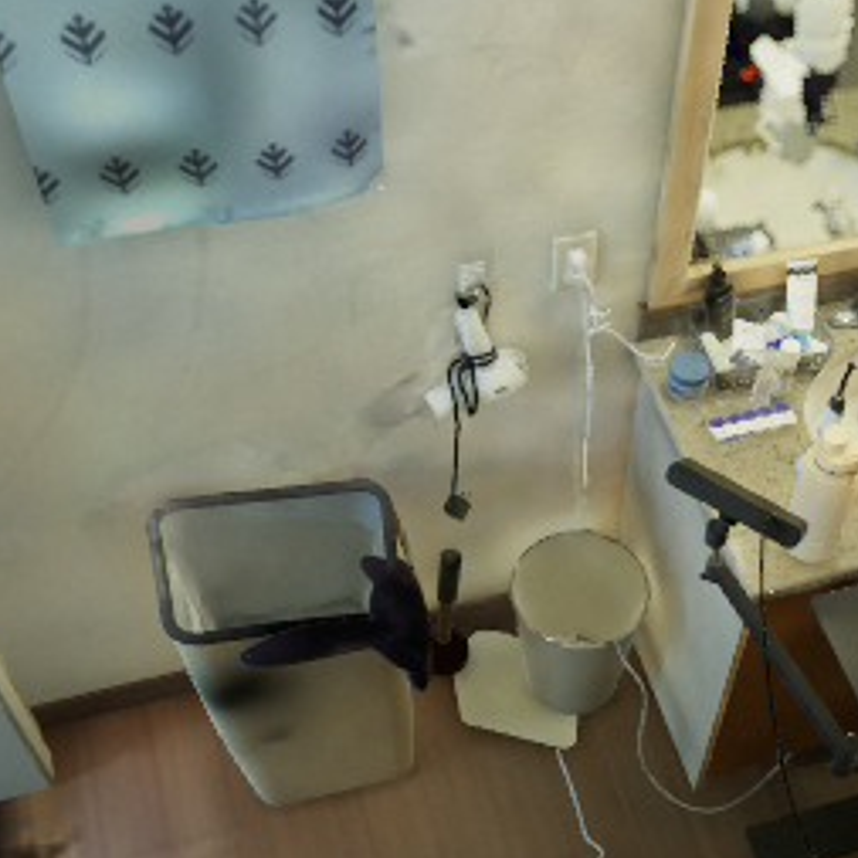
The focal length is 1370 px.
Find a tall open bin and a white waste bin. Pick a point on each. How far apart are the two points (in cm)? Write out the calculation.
Tall open bin: at (303, 578), depth ~ 260.0 cm
White waste bin: at (581, 601), depth ~ 292.5 cm
Offset across the image ~ 52.4 cm
Depth offset = 292.5 - 260.0 = 32.5 cm
Straight-line distance = sqrt(offset across the image**2 + depth offset**2) = sqrt(52.4**2 + 32.5**2) = 61.7 cm
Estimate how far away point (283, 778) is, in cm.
263.6
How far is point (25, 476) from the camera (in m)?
2.210
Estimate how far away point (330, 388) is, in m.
2.278
